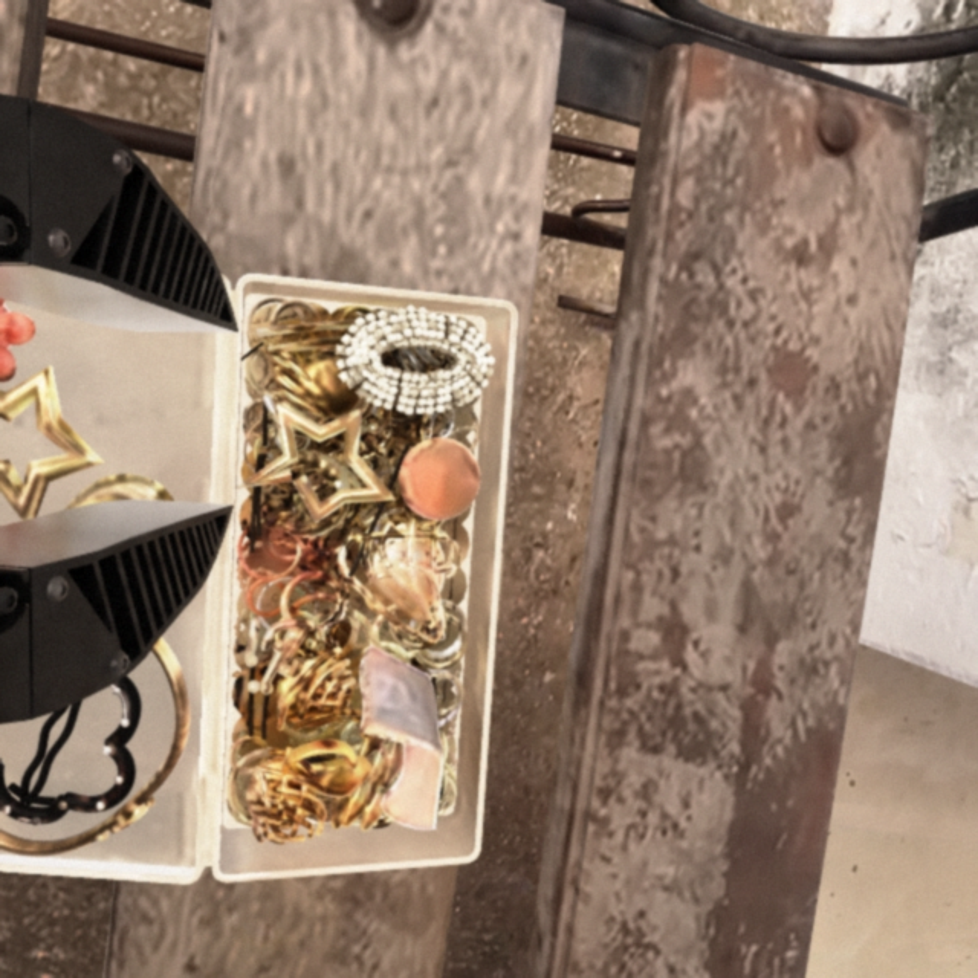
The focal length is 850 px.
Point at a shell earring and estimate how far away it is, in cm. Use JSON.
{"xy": [413, 563], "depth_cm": 23.4}
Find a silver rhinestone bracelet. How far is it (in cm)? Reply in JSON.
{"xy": [439, 390], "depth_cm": 22.5}
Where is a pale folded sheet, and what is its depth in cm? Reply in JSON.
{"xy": [395, 709], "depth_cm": 23.0}
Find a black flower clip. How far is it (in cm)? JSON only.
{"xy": [129, 775], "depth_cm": 21.3}
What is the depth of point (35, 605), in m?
0.121
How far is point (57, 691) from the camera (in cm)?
12.7
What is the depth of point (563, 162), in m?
0.739
